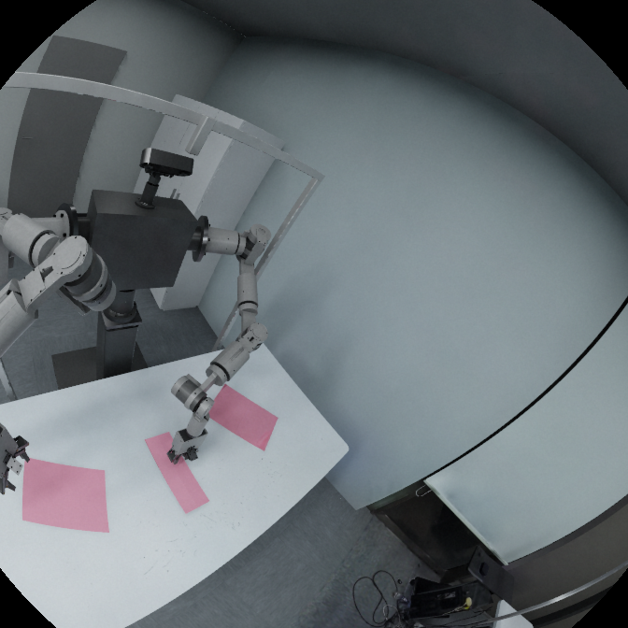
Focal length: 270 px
As the crow flies, the pink paper sheet located at <229, 404> to the spot at <341, 301> is 0.97 m.
The pink paper sheet located at <229, 404> is at a depth of 1.11 m.
Of the spot at <483, 449> and the spot at <371, 142>, the shallower in depth is the spot at <483, 449>.
In this photo, of the spot at <177, 310> and the spot at <341, 301>, the one closer to the camera is the spot at <341, 301>.
The camera sees the spot at <500, 194> at a depth of 1.14 m.
